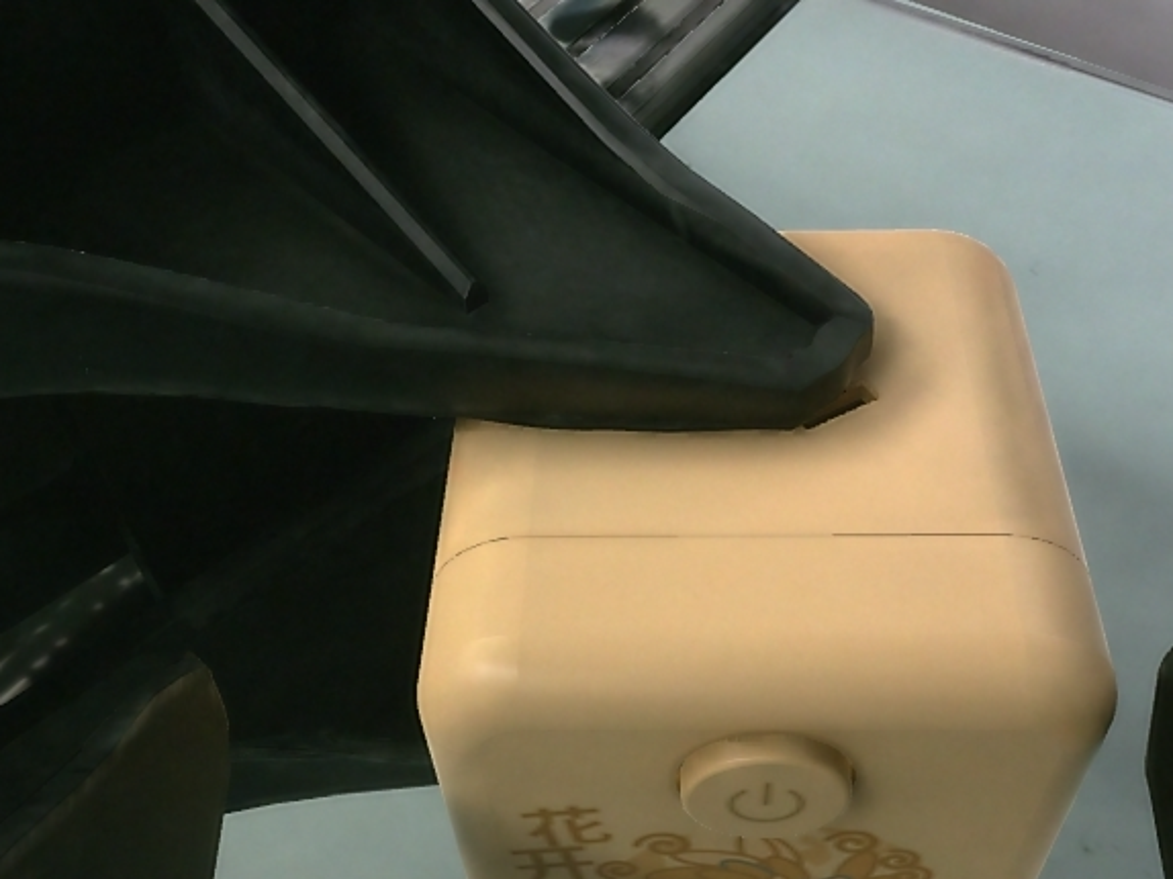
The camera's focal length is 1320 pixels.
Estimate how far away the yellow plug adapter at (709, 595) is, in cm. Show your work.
Real span ~ 5.4 cm
Opposite edges: (431, 595), (1094, 595)
Span in pixels = 1094 - 431 = 663 px
Depth = focal length * real span / span in pixels = 1320 * 5.4 / 663 = 10.8 cm
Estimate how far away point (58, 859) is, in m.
0.084
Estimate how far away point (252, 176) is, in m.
0.132
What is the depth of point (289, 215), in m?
0.129
